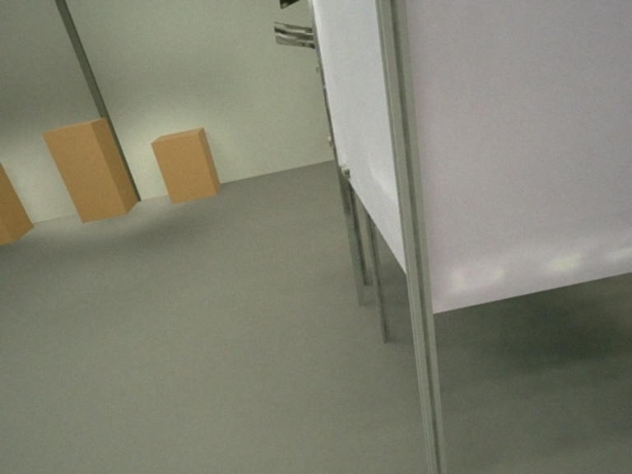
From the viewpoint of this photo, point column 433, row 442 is 79 cm away.
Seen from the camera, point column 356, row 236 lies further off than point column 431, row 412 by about 123 cm.
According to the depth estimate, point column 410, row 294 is 68 cm from the camera.
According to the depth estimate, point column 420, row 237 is 62 cm from the camera.
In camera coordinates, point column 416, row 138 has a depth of 56 cm.
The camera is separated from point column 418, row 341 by 69 cm.
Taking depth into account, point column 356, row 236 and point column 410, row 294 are 133 cm apart.
